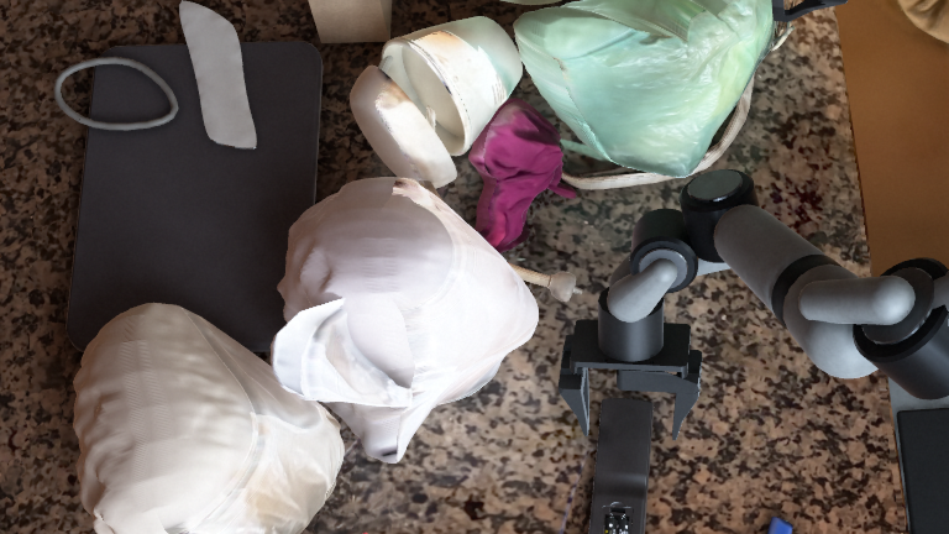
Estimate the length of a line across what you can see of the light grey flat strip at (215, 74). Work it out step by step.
Real size ≈ 4.7 cm
Endpoints: (196, 79), (243, 68)
Size in pixels = sqrt((243 - 196)^2 + (79 - 68)^2) = 48 px
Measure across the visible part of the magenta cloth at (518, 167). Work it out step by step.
Real size ≈ 10.1 cm
Endpoints: (478, 202), (559, 133)
Size in pixels = sqrt((559 - 478)^2 + (202 - 133)^2) = 106 px
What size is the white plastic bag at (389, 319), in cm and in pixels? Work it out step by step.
Real size ≈ 22.5 cm
Endpoints: (290, 226), (470, 395)
Size in pixels = sqrt((470 - 290)^2 + (395 - 226)^2) = 247 px
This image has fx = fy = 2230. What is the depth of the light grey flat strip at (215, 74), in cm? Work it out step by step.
Distance from the camera = focal length * real size / size in pixels = 2230 * 4.7 / 48 = 218.4 cm
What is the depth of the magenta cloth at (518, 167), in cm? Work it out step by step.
Distance from the camera = focal length * real size / size in pixels = 2230 * 10.1 / 106 = 212.5 cm
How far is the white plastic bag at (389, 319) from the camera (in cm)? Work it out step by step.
Distance from the camera = focal length * real size / size in pixels = 2230 * 22.5 / 247 = 203.1 cm
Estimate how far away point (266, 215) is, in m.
2.134
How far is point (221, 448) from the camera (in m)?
1.878
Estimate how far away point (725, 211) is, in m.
1.829
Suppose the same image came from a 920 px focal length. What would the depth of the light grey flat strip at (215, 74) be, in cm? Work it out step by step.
Distance from the camera = focal length * real size / size in pixels = 920 * 4.7 / 48 = 90.1 cm
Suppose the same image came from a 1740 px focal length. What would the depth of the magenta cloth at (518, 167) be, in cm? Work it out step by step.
Distance from the camera = focal length * real size / size in pixels = 1740 * 10.1 / 106 = 165.8 cm
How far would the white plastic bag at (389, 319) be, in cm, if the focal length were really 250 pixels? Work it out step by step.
Distance from the camera = focal length * real size / size in pixels = 250 * 22.5 / 247 = 22.8 cm
